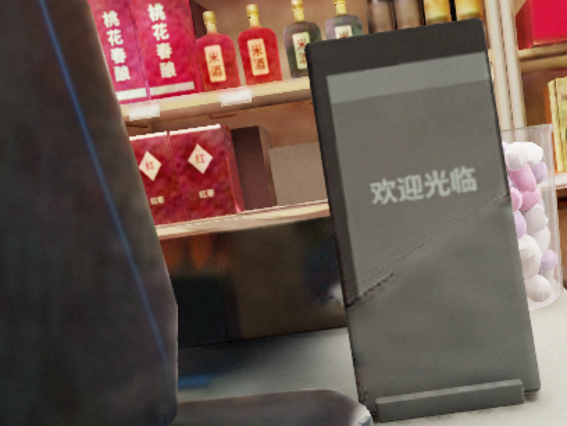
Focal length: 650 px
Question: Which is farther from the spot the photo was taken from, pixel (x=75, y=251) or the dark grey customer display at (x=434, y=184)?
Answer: I'd go with the dark grey customer display at (x=434, y=184).

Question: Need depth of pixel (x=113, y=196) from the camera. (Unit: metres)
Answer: The depth is 0.251 m.

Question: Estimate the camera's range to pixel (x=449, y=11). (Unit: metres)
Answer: The depth is 1.750 m.

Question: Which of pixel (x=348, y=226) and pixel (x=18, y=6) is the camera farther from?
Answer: pixel (x=348, y=226)

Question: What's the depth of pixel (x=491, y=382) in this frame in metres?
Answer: It's about 0.273 m away.

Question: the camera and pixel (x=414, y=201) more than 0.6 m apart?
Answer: no

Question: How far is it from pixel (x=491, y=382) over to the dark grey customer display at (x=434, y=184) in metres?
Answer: It's about 0.092 m.

